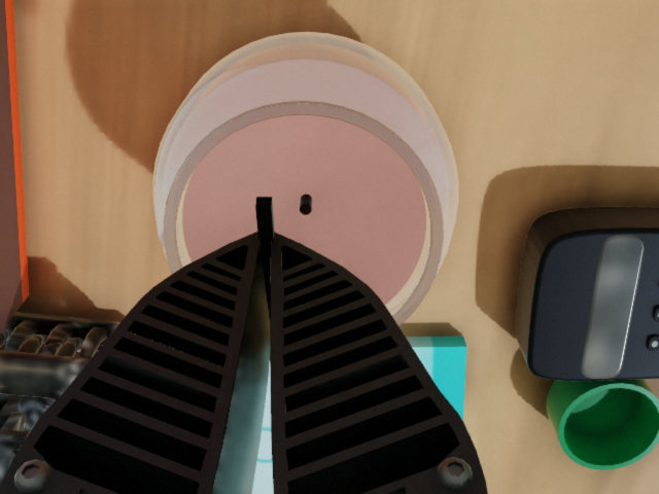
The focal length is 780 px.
3D distance between point (250, 167) and point (362, 355): 7.9cm
range to point (250, 167): 17.1cm
camera range to point (332, 336): 10.1cm
nearer the camera, point (362, 355) or point (7, 124): point (362, 355)
point (163, 398) depth value: 9.4cm
point (470, 469) range from camera: 8.6cm
